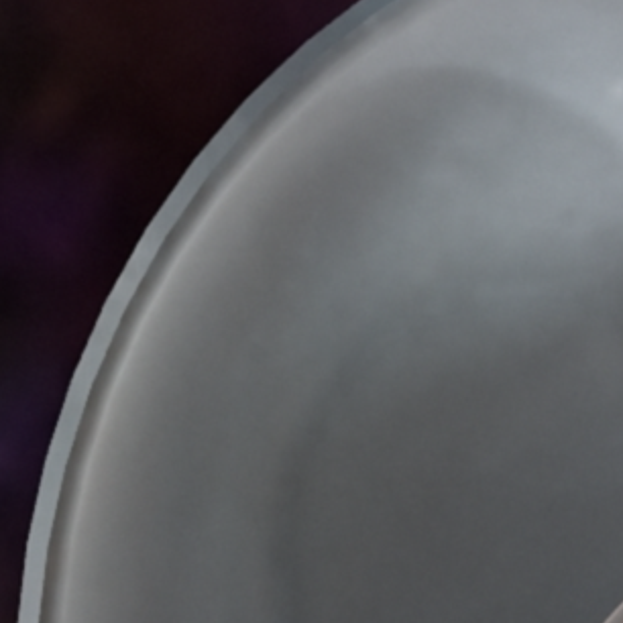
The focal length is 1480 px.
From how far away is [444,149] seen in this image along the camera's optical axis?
0.167 m

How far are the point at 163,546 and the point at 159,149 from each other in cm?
5.1

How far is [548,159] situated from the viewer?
6.92 inches

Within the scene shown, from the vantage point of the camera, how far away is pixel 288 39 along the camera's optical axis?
0.615 ft

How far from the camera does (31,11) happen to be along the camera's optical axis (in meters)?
0.177

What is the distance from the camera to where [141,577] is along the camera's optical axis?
0.155 metres

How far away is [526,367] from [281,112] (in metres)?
0.075

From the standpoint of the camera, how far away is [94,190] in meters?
0.181

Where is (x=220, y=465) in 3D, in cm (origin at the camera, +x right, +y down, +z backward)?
(-1.0, 1.8, -16.8)

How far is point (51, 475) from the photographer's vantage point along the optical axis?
0.119m

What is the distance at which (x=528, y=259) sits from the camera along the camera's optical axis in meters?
0.185

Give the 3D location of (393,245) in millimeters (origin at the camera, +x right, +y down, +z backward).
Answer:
(10, -8, -175)

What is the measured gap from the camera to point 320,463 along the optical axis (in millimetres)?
180

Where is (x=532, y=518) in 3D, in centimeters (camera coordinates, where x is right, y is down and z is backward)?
(2.9, 2.7, -19.2)
